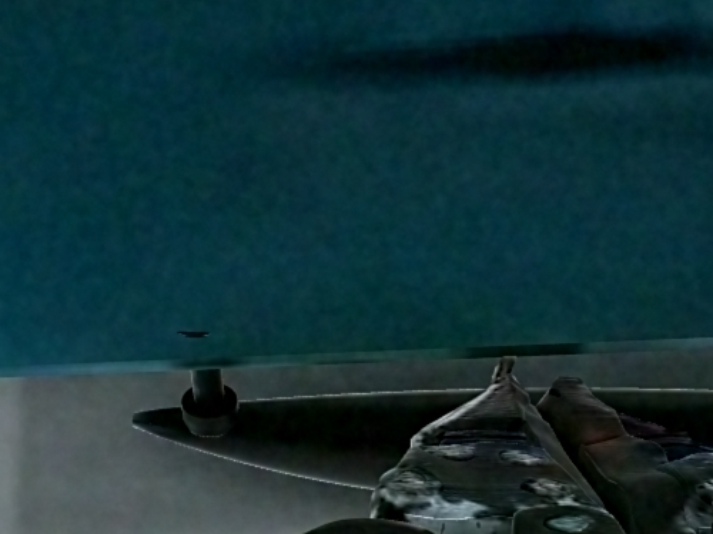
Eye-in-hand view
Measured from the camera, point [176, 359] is 19 cm away.
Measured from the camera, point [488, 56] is 24 cm away.
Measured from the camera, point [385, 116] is 23 cm away.
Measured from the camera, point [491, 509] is 13 cm away.
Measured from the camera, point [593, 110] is 23 cm away.
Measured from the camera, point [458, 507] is 13 cm away.
